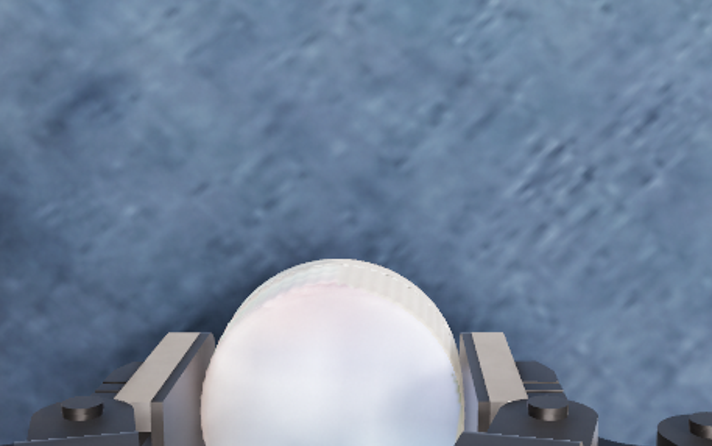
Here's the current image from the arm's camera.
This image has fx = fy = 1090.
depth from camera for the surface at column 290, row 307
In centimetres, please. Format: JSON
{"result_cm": 16}

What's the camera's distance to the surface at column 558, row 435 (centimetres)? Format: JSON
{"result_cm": 12}

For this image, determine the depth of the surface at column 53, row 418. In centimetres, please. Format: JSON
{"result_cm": 13}

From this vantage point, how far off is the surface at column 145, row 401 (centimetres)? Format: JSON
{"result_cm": 14}

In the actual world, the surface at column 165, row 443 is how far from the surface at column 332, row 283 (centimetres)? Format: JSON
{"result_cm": 4}

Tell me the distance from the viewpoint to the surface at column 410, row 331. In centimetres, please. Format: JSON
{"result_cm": 16}

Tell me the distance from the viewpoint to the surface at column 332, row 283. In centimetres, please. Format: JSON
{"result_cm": 16}

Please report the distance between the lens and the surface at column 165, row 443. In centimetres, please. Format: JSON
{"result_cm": 14}

